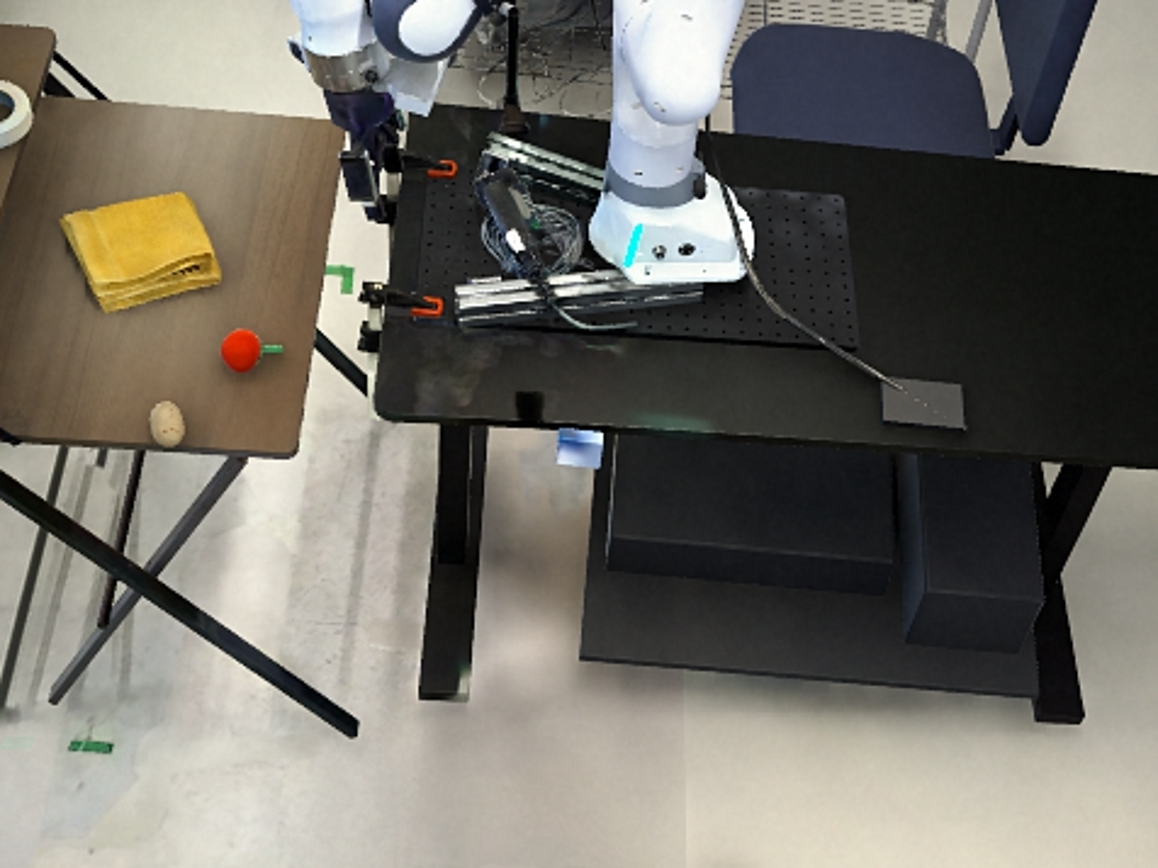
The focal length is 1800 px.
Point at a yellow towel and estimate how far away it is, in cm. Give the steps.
Position in the image: (154, 232)
Endpoints: (80, 265), (206, 232)
Size in the image = √((206 - 80)² + (265 - 232)²) = 130 px
Real size ≈ 17.1 cm
Depth = focal length · real size / size in the image = 1800 · 17.1 / 130 = 236.8 cm
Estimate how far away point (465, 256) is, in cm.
244.9
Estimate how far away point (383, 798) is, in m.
2.801
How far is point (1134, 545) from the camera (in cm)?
330.5
